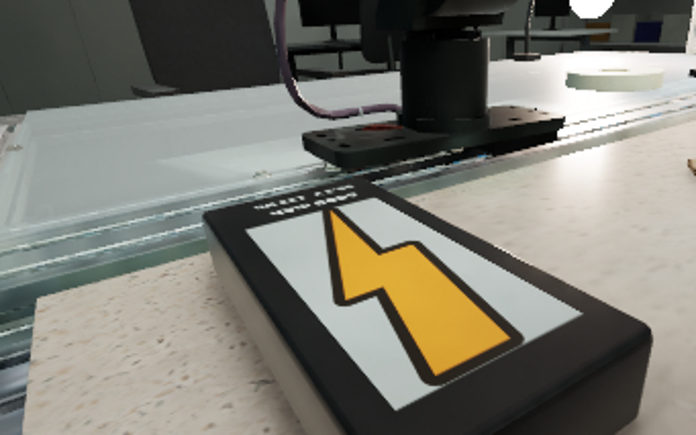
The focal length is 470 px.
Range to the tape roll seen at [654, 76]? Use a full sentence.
The tape roll seen at [654, 76] has a depth from the camera of 52.3 cm.

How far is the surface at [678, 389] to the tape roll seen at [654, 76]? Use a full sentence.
The Euclidean distance from the surface at [678, 389] to the tape roll seen at [654, 76] measures 55.2 cm.

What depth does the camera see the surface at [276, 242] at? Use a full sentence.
The distance between the lens and the surface at [276, 242] is 16.3 cm.

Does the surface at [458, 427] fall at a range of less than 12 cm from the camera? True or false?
True

